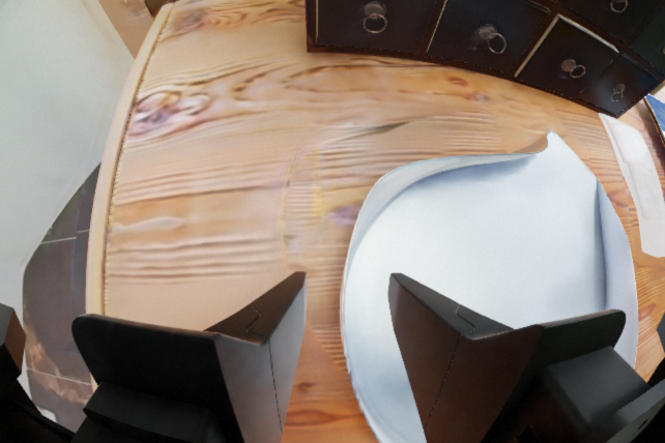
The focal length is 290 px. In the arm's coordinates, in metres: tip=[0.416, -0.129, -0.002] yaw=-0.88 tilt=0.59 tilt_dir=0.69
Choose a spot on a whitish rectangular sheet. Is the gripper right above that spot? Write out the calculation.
Whitish rectangular sheet: at (636, 146)
Spot straight below the gripper: (343, 289)
Gap right in the image ≈ 0.392 m
Gap up in the image ≈ 0.161 m
Image right, in the arm's axes = (cos(yaw), sin(yaw)) = (cos(-0.88), sin(-0.88)) = (0.637, -0.771)
Image up, in the arm's axes = (-sin(yaw), cos(yaw)) = (0.771, 0.637)
Move = gap right × image right + gap up × image up = 0.392 × (0.637, -0.771) + 0.161 × (0.771, 0.637) = (0.374, -0.200) m
New position = tip + move = (0.416, -0.129) + (0.374, -0.200) = (0.790, -0.329) m
Length of the move = √(0.374² + (-0.200)²) = 0.424 m
Lined up (within 0.02 m)? 0.424 ≥ 0.02, so no
